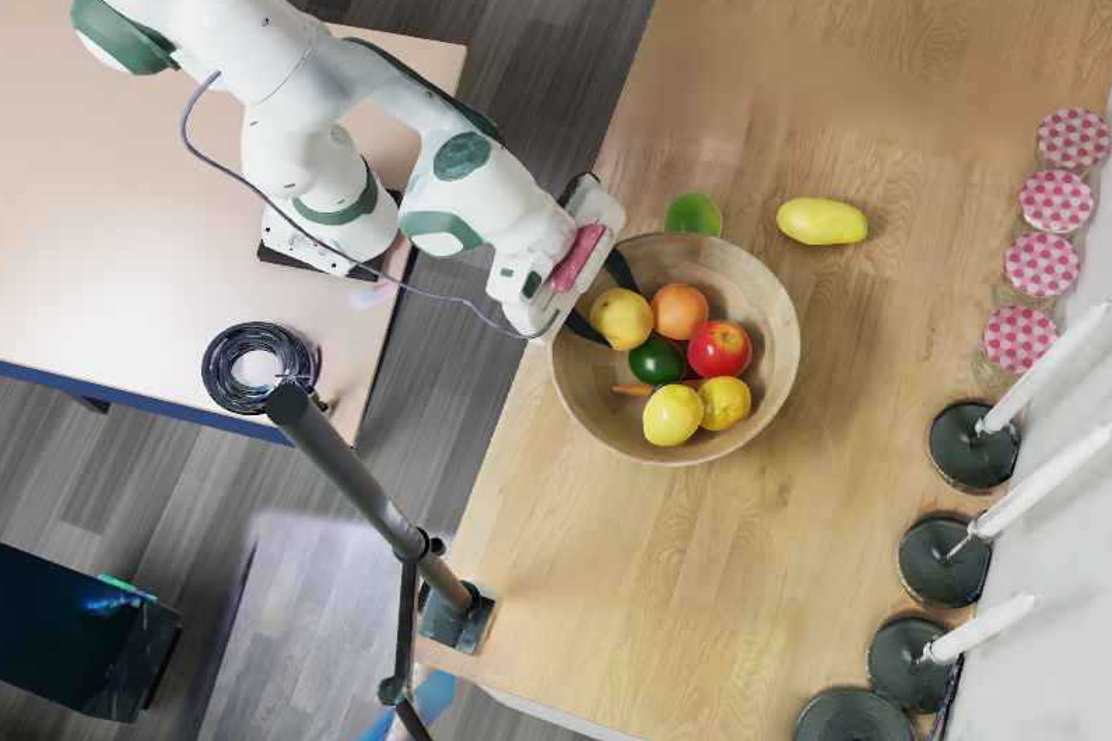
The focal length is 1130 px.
**How wide is the yellow lemon at pixel 680,407, for grasping purposes?**
0.07 m

**Width across the yellow round fruit at pixel 620,309, please.**
0.08 m

**How much distance separates the camera from the yellow round fruit at pixel 620,309?**
1.44 m

**Checking: how far is the dark green fruit at pixel 667,362 from the yellow lemon at pixel 680,407?**
0.10 m

